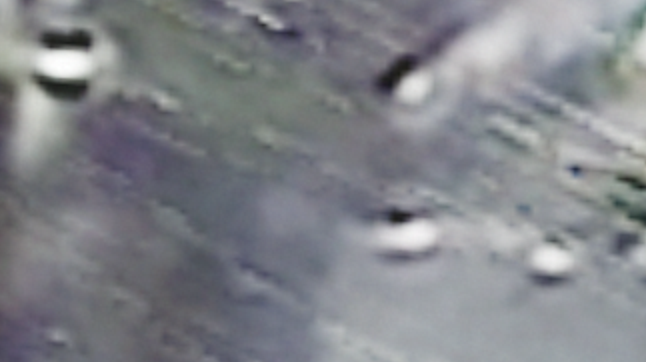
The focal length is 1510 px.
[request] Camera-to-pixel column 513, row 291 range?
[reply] 0.096 metres
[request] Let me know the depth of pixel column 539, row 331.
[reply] 0.096 metres
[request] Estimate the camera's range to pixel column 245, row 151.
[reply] 0.098 metres
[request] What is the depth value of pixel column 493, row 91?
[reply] 0.096 metres
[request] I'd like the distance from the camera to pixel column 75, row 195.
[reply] 0.099 metres
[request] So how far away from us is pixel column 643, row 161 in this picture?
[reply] 0.095 metres
